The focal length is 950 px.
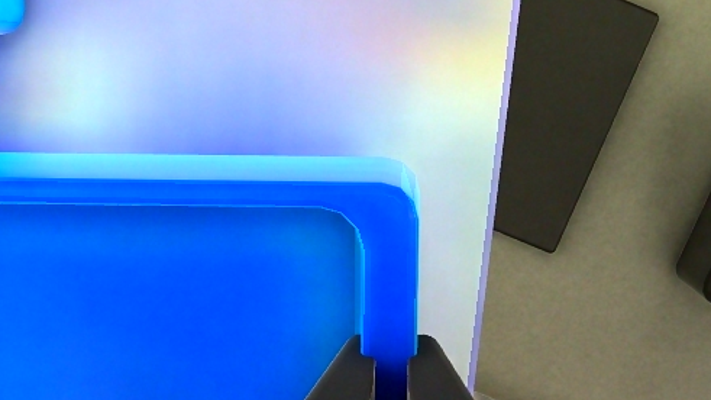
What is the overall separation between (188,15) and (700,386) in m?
0.67

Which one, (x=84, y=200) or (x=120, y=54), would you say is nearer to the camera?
(x=84, y=200)

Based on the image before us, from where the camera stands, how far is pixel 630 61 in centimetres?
70.9

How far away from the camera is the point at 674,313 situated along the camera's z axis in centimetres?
74.1

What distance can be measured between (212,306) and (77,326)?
0.02 metres

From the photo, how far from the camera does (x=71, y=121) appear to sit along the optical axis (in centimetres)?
18.1

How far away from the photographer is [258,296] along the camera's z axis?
12.4cm

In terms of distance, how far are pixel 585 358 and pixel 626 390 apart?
4.2 cm

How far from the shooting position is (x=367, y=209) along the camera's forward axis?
100 millimetres

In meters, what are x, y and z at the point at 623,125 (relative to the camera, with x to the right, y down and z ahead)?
(0.206, -0.057, 0.723)

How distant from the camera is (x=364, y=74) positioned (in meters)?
0.18

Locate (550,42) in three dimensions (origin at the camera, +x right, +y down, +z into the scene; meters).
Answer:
(0.148, -0.119, 0.711)

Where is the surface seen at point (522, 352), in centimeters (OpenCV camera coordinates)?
(13.3, 12.2, 75.2)

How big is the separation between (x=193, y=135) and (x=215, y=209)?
0.06m

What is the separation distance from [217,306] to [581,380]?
67.2 centimetres

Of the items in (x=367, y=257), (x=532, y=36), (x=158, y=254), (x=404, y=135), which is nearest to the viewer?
(x=367, y=257)

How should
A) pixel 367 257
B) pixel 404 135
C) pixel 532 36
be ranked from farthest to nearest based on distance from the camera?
1. pixel 532 36
2. pixel 404 135
3. pixel 367 257

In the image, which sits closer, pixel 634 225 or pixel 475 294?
pixel 475 294

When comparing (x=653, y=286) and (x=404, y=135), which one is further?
(x=653, y=286)

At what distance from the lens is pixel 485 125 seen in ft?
0.58

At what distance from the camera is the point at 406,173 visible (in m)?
0.12

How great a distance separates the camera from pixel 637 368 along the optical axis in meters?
0.75
